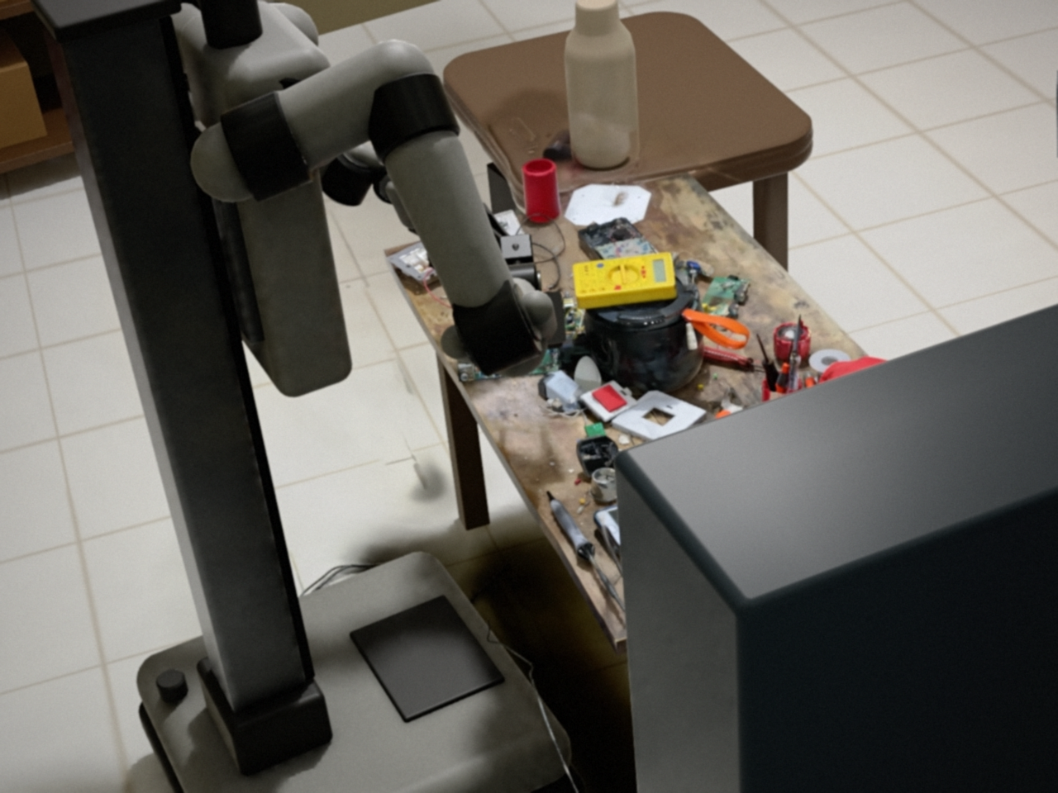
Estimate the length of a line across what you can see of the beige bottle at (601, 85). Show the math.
Physical size ~ 11.2 cm
Opposite edges: (567, 87), (636, 84)
Size in pixels = sqrt((636 - 567)**2 + (87 - 84)**2) = 69 px
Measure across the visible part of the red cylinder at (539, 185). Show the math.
Physical size ~ 8.8 cm
Opposite edges: (537, 158), (543, 214)
Size in pixels = sqrt((543 - 537)**2 + (214 - 158)**2) = 56 px
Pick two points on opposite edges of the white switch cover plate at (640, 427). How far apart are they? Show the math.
Physical size ~ 10.3 cm
Opposite edges: (614, 427), (687, 403)
Size in pixels = sqrt((687 - 614)**2 + (427 - 403)**2) = 77 px
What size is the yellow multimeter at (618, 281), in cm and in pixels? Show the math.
Physical size ~ 13.2 cm
Opposite edges: (574, 286), (674, 275)
Size in pixels = sqrt((674 - 574)**2 + (286 - 275)**2) = 101 px
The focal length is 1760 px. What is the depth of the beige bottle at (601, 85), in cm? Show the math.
Distance from the camera = focal length * physical size / size in pixels = 1760 * 11.2 / 69 = 285.7 cm
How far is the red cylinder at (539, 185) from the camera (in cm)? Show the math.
Distance from the camera = focal length * physical size / size in pixels = 1760 * 8.8 / 56 = 276.6 cm
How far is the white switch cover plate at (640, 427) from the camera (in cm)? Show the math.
Distance from the camera = focal length * physical size / size in pixels = 1760 * 10.3 / 77 = 235.4 cm
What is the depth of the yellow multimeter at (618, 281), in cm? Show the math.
Distance from the camera = focal length * physical size / size in pixels = 1760 * 13.2 / 101 = 230.0 cm
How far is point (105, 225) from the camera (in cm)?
184.8
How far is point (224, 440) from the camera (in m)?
2.028
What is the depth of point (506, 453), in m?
2.265
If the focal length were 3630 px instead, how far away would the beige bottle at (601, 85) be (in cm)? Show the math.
Distance from the camera = focal length * physical size / size in pixels = 3630 * 11.2 / 69 = 589.2 cm
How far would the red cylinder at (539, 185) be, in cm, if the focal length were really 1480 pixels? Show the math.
Distance from the camera = focal length * physical size / size in pixels = 1480 * 8.8 / 56 = 232.6 cm
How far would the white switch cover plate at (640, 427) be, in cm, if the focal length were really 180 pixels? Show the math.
Distance from the camera = focal length * physical size / size in pixels = 180 * 10.3 / 77 = 24.1 cm
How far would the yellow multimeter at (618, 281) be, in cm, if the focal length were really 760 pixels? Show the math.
Distance from the camera = focal length * physical size / size in pixels = 760 * 13.2 / 101 = 99.3 cm
